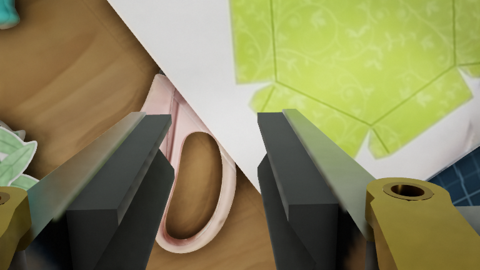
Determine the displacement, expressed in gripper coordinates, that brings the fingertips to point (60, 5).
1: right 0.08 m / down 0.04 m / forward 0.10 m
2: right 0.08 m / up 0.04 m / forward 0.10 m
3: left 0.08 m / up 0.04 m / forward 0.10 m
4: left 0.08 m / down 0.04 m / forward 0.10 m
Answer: 3: left 0.08 m / up 0.04 m / forward 0.10 m
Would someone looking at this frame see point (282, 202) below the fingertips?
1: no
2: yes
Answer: 2: yes
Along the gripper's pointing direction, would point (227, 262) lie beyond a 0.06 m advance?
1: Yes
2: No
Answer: 1: Yes
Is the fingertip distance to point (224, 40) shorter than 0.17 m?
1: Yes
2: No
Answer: 1: Yes
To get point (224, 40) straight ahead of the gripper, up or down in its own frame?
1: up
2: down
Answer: 1: up
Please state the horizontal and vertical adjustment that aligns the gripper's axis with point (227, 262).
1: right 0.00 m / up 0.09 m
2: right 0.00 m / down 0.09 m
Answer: 2: right 0.00 m / down 0.09 m
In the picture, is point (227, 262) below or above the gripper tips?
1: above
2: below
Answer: 2: below
